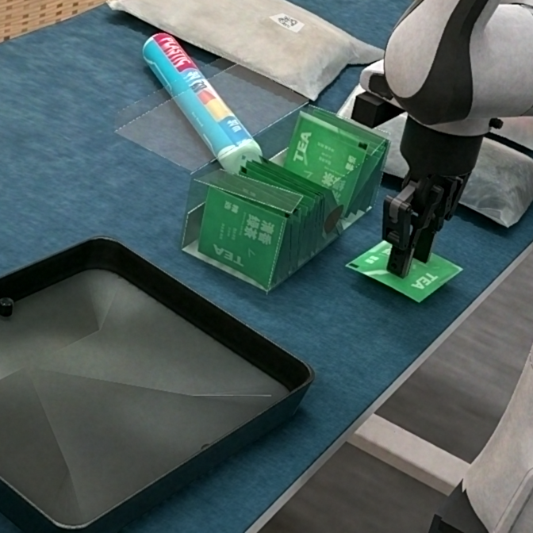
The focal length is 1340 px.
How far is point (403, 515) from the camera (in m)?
2.148
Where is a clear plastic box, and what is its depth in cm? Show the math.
Pixel: (235, 246)
Edges: (245, 144), (327, 245)
Span in the image = sqrt((327 - 245)^2 + (245 - 144)^2) = 130 px
Real span: about 13.6 cm
Depth = focal length * real span / span in the image = 1340 * 13.6 / 130 = 140.2 cm
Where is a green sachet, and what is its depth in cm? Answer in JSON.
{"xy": [377, 259], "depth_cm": 136.0}
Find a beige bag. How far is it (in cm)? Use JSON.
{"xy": [205, 9], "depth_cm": 178.6}
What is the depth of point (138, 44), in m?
1.754
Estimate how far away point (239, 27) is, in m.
1.747
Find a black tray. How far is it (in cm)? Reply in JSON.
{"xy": [124, 362], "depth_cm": 117.1}
